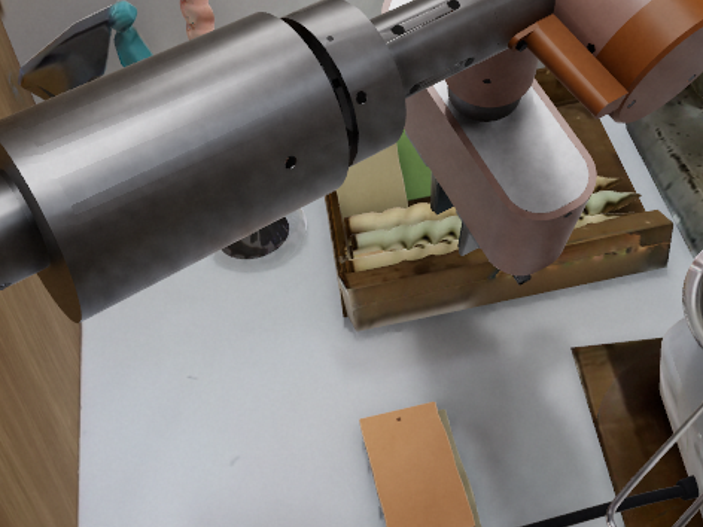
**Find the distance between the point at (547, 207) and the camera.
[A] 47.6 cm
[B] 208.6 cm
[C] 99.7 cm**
A

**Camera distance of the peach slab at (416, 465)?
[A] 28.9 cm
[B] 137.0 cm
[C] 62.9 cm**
C

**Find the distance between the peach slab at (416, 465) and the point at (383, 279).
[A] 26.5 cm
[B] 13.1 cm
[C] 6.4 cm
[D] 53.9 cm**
B

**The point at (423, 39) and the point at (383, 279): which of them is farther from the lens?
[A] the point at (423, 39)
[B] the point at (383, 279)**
B

